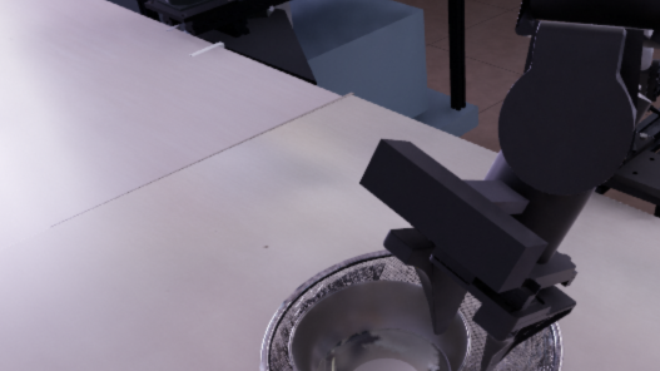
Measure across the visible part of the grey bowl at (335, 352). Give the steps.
Physical span ≈ 13.2 cm
Edge pixels: (289, 359), (468, 359)
Span in the image = 468 - 289 = 179 px
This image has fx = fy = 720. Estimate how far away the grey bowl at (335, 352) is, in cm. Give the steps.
Distance from the camera = focal length * physical span / span in the image = 720 * 13.2 / 179 = 53.1 cm
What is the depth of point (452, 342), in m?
0.57
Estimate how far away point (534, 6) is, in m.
0.36
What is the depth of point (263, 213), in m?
0.80
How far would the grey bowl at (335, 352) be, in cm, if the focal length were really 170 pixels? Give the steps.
Distance from the camera = focal length * physical span / span in the image = 170 * 13.2 / 179 = 12.5 cm
